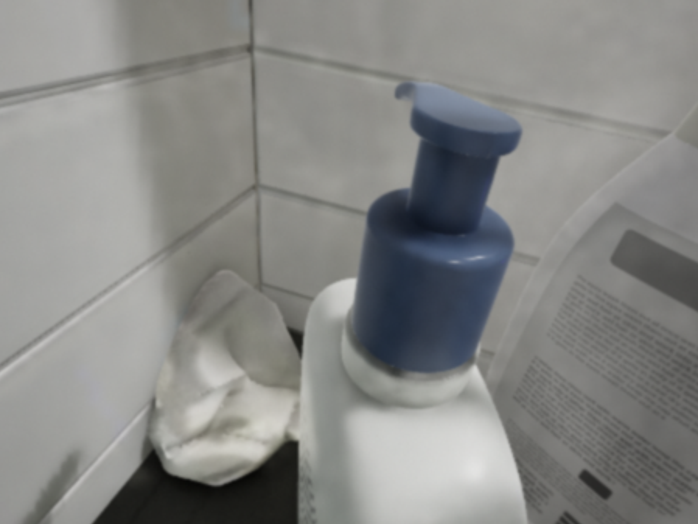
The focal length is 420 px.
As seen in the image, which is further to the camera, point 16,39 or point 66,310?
point 66,310

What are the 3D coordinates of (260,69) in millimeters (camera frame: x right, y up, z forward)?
(-43, 96, 211)

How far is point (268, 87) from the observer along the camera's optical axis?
0.215 meters

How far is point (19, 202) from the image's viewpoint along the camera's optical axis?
12.9 cm

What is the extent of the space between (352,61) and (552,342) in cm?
15.2

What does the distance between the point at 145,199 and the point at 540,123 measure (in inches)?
6.62

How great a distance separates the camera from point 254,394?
23.5 centimetres

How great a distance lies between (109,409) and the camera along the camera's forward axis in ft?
0.627

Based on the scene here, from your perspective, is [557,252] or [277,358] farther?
[277,358]

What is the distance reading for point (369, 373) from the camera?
0.091 m

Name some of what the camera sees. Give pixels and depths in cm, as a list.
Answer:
- crumpled white wad (238, 369): 23.3 cm

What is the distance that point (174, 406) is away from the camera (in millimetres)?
216

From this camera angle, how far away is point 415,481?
8.2cm

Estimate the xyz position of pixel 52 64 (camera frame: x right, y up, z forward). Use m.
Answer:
(-0.082, 0.055, 0.125)

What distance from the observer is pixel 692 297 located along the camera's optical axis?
115mm

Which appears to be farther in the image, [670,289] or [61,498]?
[61,498]

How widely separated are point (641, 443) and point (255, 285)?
228 mm

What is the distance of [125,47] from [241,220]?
11.3cm
